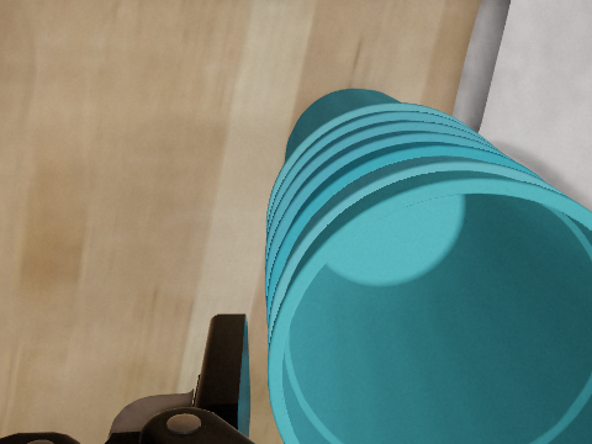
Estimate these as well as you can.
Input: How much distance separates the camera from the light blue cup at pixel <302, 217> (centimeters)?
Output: 17.7 cm
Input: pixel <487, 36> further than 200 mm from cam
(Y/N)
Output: Y
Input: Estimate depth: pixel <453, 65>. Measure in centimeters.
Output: 34.8 cm
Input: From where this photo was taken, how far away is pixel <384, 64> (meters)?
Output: 0.347 m
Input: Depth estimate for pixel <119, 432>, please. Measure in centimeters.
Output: 11.9 cm
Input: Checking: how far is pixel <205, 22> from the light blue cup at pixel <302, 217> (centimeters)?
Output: 18.5 cm
